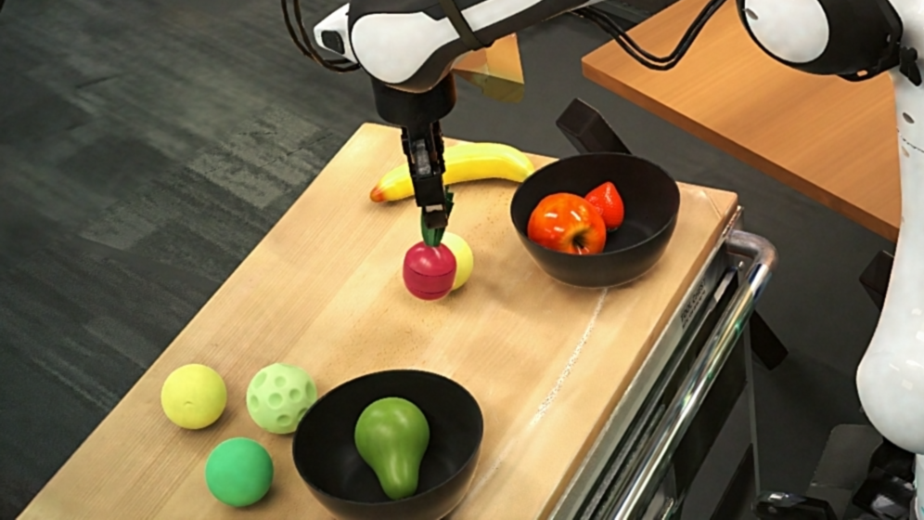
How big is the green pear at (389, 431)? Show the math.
True span ≈ 7.6 cm
Endpoints: (371, 404), (418, 475)
Span in the image = √((418 − 371)² + (475 − 404)²) = 85 px
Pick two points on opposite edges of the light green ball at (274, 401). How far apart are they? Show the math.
True span ≈ 6.5 cm
Endpoints: (258, 425), (300, 367)
Span in the image = √((300 − 258)² + (425 − 367)²) = 72 px
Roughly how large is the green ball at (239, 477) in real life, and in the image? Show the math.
True span ≈ 6.0 cm
Endpoints: (239, 437), (239, 506)
Span in the image = 506 − 437 = 69 px
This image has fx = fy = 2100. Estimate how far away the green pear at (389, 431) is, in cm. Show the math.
Depth = focal length × true span / span in the image = 2100 × 7.6 / 85 = 187.8 cm
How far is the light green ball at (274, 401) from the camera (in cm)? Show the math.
Depth = focal length × true span / span in the image = 2100 × 6.5 / 72 = 189.6 cm
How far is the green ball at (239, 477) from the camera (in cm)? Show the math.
Depth = focal length × true span / span in the image = 2100 × 6.0 / 69 = 182.6 cm
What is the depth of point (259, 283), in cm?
214.1
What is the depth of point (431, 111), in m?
1.87
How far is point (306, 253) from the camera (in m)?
2.17
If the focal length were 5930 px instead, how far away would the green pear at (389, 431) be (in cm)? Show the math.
Depth = focal length × true span / span in the image = 5930 × 7.6 / 85 = 530.2 cm
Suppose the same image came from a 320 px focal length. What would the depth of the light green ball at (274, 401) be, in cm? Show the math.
Depth = focal length × true span / span in the image = 320 × 6.5 / 72 = 28.9 cm
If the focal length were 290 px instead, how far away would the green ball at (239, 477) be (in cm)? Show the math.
Depth = focal length × true span / span in the image = 290 × 6.0 / 69 = 25.2 cm
